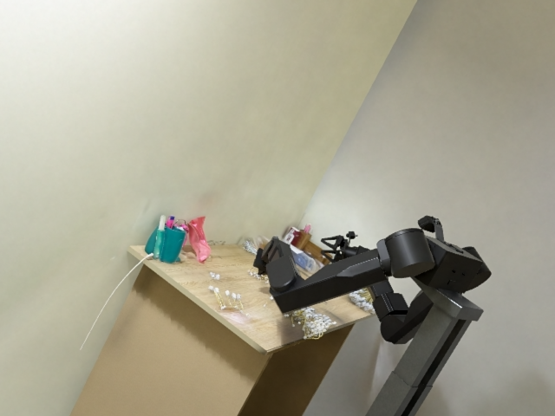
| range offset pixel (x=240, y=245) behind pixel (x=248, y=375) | 0.76m |
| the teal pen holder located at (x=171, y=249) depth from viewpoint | 1.98m |
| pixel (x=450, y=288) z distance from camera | 1.78m |
